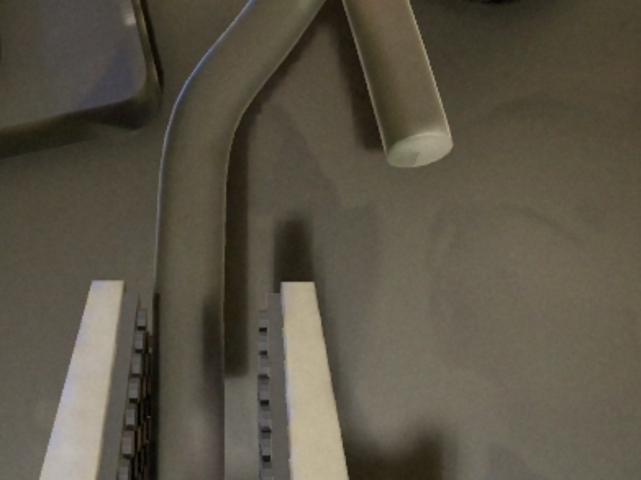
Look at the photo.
What's the z-distance of the surface at column 418, row 102 from the camera? Report lengths in centimeters. No need to be exact. -> 13
What's the z-distance of the surface at column 233, row 117 from the camera? Report lengths in centimeters. No need to be exact. -> 13
What's the z-distance of the surface at column 290, row 4 from the camera? Report lengths in centimeters. No need to be exact. -> 14
What's the z-distance of the surface at column 199, row 87 from the camera? Report lengths in centimeters. No need to be exact. -> 13
